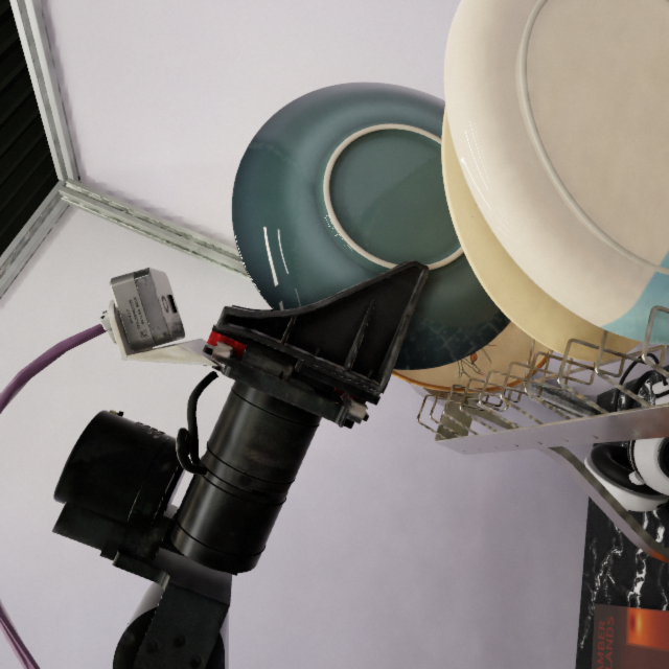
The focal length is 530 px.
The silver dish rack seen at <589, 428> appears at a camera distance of 29.3 cm.
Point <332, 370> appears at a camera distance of 29.1 cm.
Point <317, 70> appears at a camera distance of 55.8 cm.
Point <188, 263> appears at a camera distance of 85.8 cm.
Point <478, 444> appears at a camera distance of 42.4 cm.
